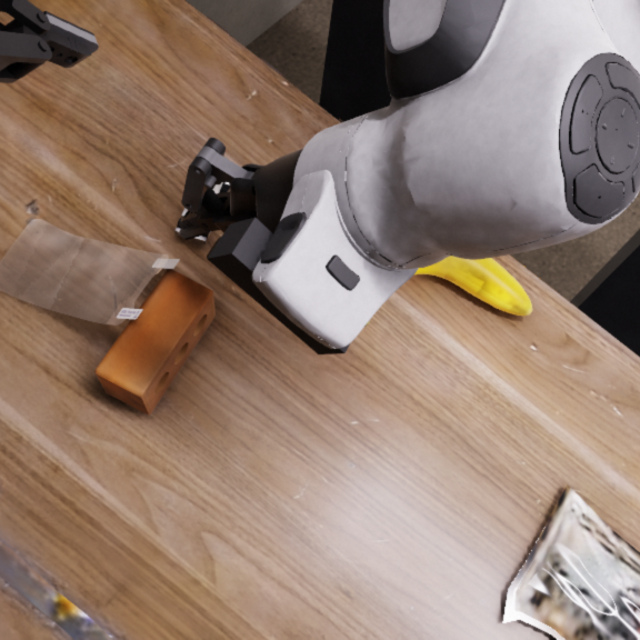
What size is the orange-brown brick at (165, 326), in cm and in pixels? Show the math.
Real size ≈ 10.6 cm
Edges: (118, 398), (195, 282)
Apparent size = √((195 - 118)² + (398 - 282)²) = 139 px
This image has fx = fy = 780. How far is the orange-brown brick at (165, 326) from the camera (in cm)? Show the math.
Distance = focal length × real size / apparent size = 780 × 10.6 / 139 = 59.5 cm
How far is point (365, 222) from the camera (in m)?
0.396
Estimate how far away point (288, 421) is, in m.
0.641
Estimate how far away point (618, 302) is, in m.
1.095
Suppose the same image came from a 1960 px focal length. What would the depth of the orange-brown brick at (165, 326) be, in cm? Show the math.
Distance = focal length × real size / apparent size = 1960 × 10.6 / 139 = 149.5 cm
